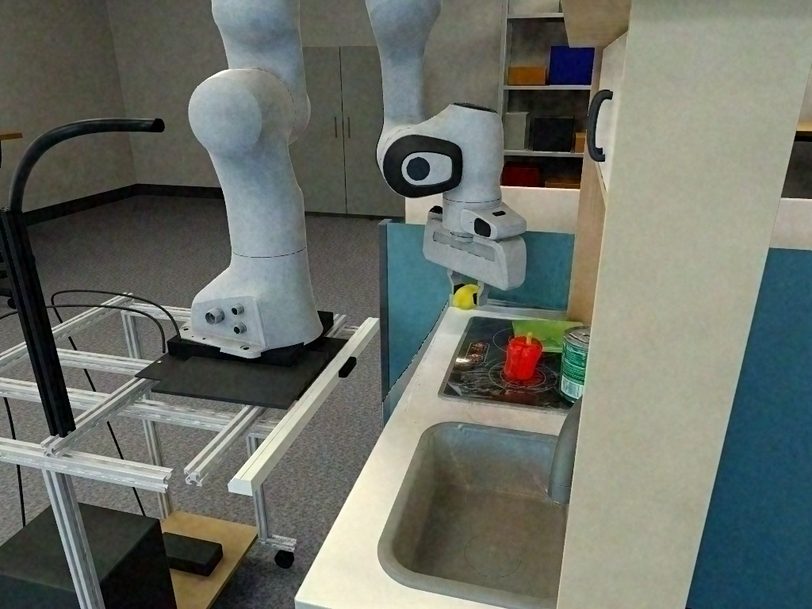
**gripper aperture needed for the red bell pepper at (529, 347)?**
4.1 cm.

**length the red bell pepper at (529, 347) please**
5.9 cm.

